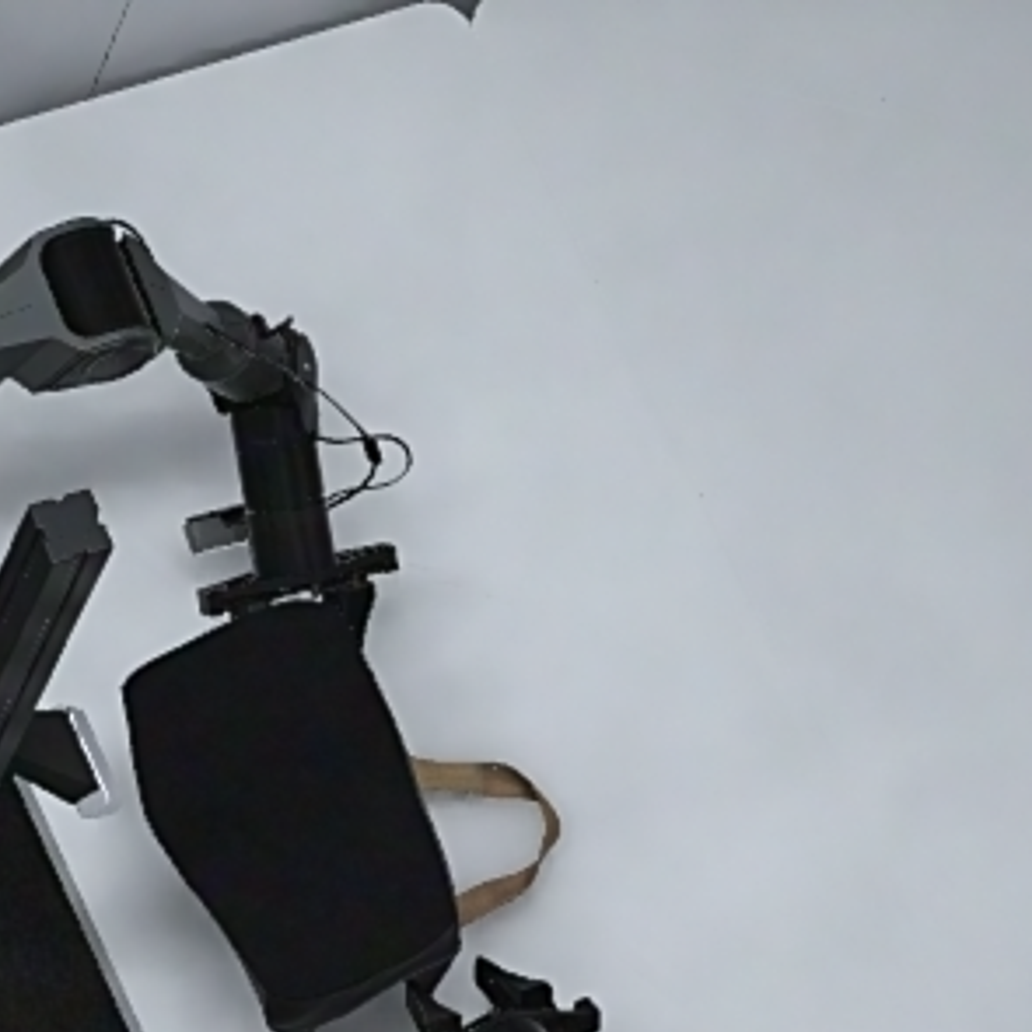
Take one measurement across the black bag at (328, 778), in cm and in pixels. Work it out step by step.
Real size ≈ 28.1 cm
Edge pixels: (234, 619), (444, 974)
Size in the image = √((444 - 234)² + (974 - 619)²) = 412 px
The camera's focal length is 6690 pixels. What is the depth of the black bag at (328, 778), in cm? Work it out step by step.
Distance = focal length × real size / size in the image = 6690 × 28.1 / 412 = 456.3 cm
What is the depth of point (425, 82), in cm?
496.7
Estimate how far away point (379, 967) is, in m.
4.457
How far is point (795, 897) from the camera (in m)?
4.788
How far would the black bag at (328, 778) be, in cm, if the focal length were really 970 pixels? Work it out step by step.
Distance = focal length × real size / size in the image = 970 × 28.1 / 412 = 66.2 cm
